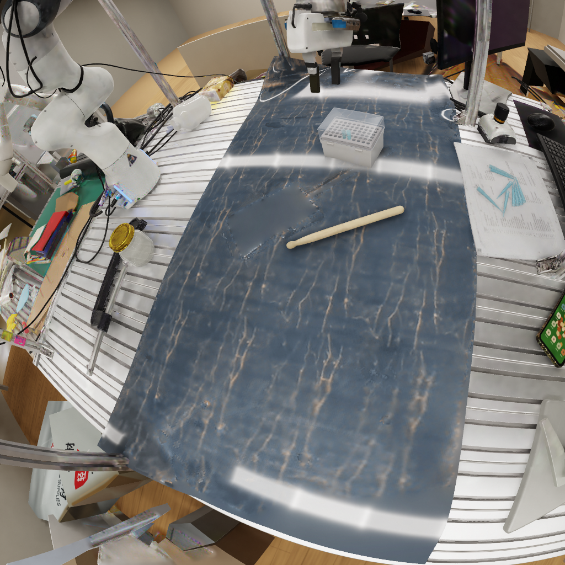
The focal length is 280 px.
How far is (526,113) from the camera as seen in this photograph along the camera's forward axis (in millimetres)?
468

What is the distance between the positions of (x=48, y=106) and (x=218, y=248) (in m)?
0.557

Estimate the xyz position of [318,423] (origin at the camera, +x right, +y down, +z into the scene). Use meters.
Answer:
(0.053, 0.209, 0.369)

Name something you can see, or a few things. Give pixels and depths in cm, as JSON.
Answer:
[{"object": "black clamp", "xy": [102, 320], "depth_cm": 50.1}, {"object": "white pipette tip box", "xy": [345, 128], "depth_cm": 48.0}, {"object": "wooden stick", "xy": [289, 244], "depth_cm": 48.6}, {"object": "jar", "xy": [138, 250], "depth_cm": 54.7}, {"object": "white plastic bottle", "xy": [189, 116], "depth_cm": 73.7}, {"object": "printed paper sheet", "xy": [521, 240], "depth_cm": 37.2}]

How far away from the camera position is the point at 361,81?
67.5 cm

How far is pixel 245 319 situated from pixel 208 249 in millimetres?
181

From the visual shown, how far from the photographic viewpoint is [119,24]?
0.515 m

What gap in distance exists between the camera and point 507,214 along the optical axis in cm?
39.8

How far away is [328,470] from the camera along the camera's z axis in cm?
33.5

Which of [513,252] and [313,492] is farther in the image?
[513,252]

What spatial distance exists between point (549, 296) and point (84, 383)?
3.274 ft

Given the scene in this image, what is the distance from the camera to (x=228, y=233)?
0.556 metres

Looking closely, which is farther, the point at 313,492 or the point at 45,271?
the point at 45,271

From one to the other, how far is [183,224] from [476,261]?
24.22 inches

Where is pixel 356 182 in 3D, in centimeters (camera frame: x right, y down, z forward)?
(14.9, -20.3, 52.0)

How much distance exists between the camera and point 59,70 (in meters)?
0.304

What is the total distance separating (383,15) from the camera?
1.067 m

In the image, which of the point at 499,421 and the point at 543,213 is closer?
the point at 499,421
